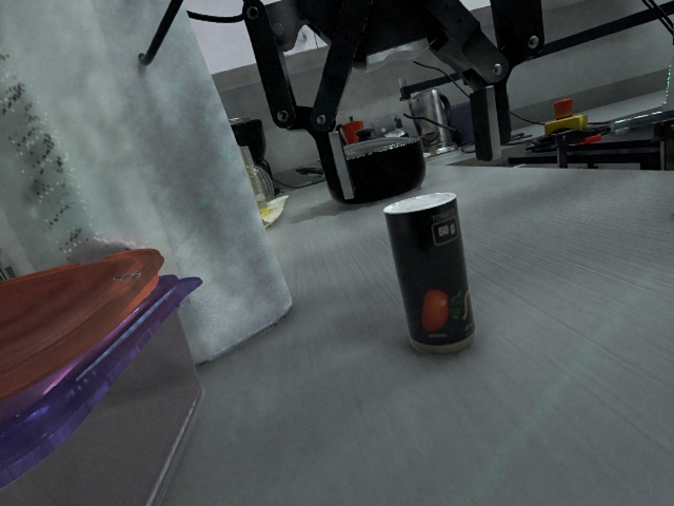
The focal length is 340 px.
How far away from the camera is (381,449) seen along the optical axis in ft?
0.50

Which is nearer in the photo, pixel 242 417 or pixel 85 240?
pixel 242 417

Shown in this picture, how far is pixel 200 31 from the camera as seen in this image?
1.18 m

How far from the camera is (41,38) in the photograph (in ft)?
0.64

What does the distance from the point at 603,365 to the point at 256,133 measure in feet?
4.72

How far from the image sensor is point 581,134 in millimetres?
681

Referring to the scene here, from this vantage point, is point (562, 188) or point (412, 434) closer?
point (412, 434)

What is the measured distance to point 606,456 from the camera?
0.13 m

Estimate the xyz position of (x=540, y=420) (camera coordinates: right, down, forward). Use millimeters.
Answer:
(87, 71, 147)

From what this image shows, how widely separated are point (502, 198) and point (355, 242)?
0.23 metres

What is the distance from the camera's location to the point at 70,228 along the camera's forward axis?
22.0 cm

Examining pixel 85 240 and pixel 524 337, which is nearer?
pixel 524 337

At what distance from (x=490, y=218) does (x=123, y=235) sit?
0.40m

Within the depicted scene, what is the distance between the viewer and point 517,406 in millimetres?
156

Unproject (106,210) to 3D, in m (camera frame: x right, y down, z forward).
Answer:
(-0.148, -0.027, 0.222)

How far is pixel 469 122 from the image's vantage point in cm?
154.0

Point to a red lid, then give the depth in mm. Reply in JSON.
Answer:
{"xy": [64, 310], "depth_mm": 141}

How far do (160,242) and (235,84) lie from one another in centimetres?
147.5

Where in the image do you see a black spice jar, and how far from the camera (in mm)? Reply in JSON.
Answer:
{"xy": [425, 244], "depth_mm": 181}
